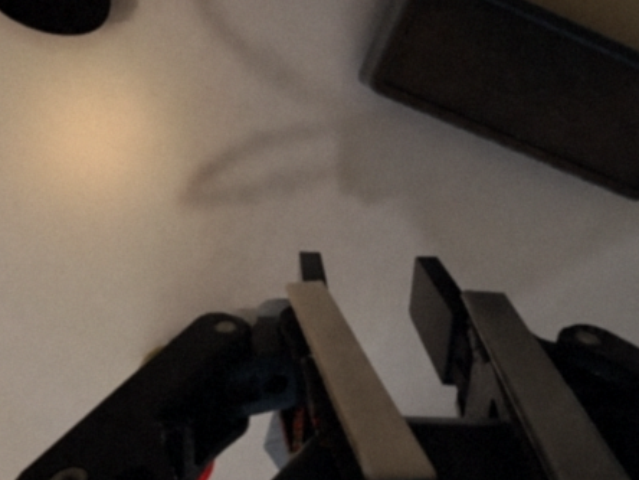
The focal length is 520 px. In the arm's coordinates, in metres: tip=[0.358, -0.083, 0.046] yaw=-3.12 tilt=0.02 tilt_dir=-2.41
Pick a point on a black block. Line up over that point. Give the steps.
Black block: at (527, 80)
Where the gripper would land: (334, 207)
Error right in the picture: about 0.066 m
Error up in the picture: about 0.063 m
Picture right, in the arm's axes = (cos(yaw), sin(yaw)) = (cos(-3.12), sin(-3.12)) = (-1.000, -0.022)
Picture up, in the arm's axes = (-sin(yaw), cos(yaw)) = (0.022, -1.000)
Move = error right * picture right + error up * picture up = 0.066 * (-1.000, -0.022) + 0.063 * (0.022, -1.000) = (-0.065, -0.064) m
Target = tip + move = (0.358, -0.083) + (-0.065, -0.064) = (0.293, -0.147) m
Distance to move = sqrt((-0.065)^2 + (-0.064)^2) = 0.091 m
Lined up already (within 0.02 m)? 0.091 >= 0.02, so no
